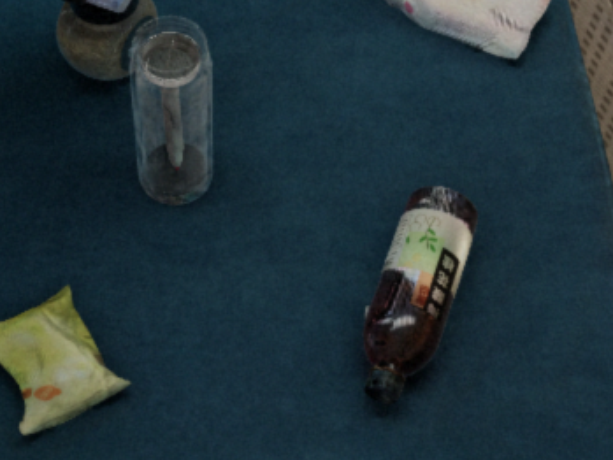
**How far away from the viewer does the surface at (438, 336) sit? Answer in a sentence.**
The estimated depth of the surface at (438, 336) from the camera is 110.4 cm.

**How far away from the viewer does the clear bottle at (169, 122) sit? Answer in a sentence.**
The camera is separated from the clear bottle at (169, 122) by 109.9 cm.

**what's the real distance the surface at (513, 160) to the dark brown drink bottle at (434, 230)
Answer in a sentence.**
Going straight from the surface at (513, 160) to the dark brown drink bottle at (434, 230) covers 16.2 cm.

**Has the yellow green snack bag at (37, 359) got more than 70 cm of space between it and the camera?**
Yes

**The surface at (547, 72) or the dark brown drink bottle at (434, 230), which one's closer? Answer in a sentence.**
Depth-wise, of the dark brown drink bottle at (434, 230) and the surface at (547, 72), the nearer is the dark brown drink bottle at (434, 230).

**distance from the yellow green snack bag at (37, 359) to the clear bottle at (169, 122)? Answer in a sentence.**
From the yellow green snack bag at (37, 359) to the clear bottle at (169, 122) it is 21.8 cm.

**the depth at the surface at (425, 202)? Answer in a sentence.**
The surface at (425, 202) sits 115.3 cm from the camera.

**does the surface at (30, 395) sit further than 60 cm away from the lens**
Yes

